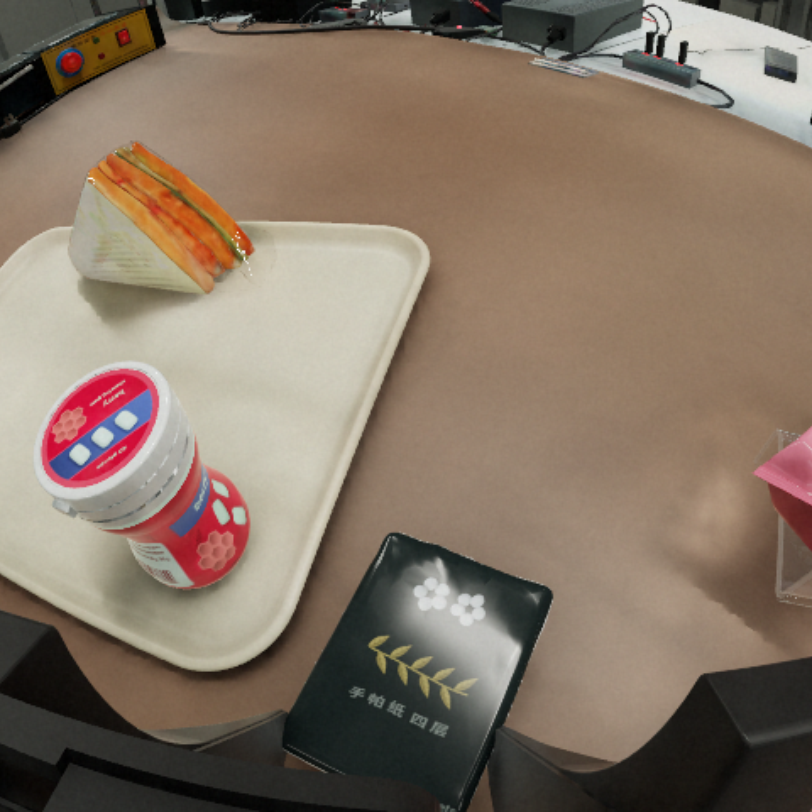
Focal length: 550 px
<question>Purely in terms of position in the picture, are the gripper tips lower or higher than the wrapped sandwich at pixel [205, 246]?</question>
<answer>lower</answer>
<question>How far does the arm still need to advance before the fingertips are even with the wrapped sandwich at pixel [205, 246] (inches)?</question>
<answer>8.6 inches</answer>
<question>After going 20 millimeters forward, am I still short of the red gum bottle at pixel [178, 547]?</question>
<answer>yes</answer>
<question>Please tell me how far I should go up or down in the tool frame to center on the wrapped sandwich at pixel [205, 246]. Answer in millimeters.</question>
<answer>129 millimeters up</answer>
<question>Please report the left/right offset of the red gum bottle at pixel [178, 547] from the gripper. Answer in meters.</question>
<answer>0.079 meters to the left</answer>
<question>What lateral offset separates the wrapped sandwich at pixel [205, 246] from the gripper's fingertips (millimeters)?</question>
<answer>124 millimeters to the left</answer>
